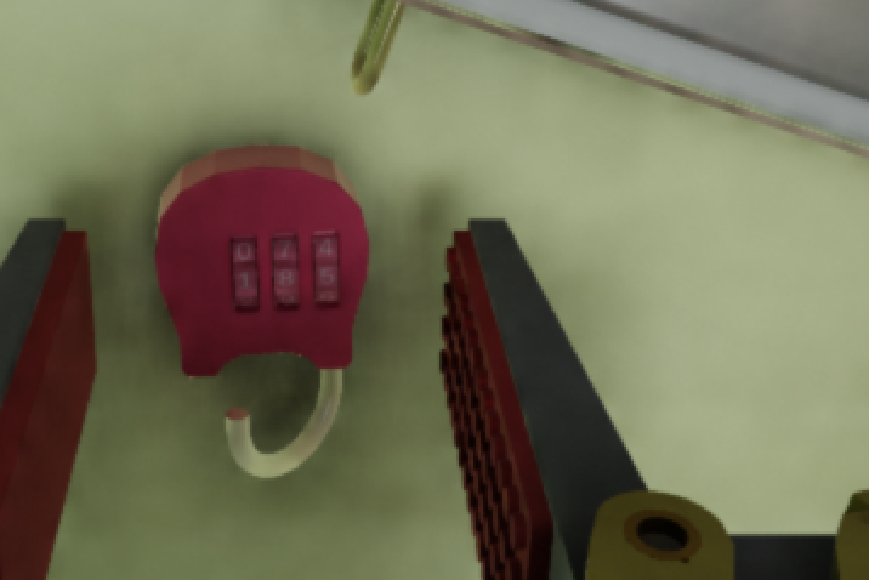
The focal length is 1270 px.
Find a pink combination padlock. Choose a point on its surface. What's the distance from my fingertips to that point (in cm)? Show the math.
Where the fingertips would meet: pixel (267, 300), depth ≈ 16.6 cm
Pink combination padlock: pixel (292, 253), depth ≈ 18.0 cm
Ahead = object depth - fingertip depth = 18.0 - 16.6 = 1.4 cm
Right of the fingertips ≈ 0.3 cm
Down from the fingertips ≈ -0.5 cm
Total distance = √(ahead² + right² + down²) = √(1.4² + 0.3² + (-0.5)²) = 1.5 cm
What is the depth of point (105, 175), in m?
0.190
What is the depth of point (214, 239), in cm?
17.9
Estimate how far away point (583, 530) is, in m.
0.108
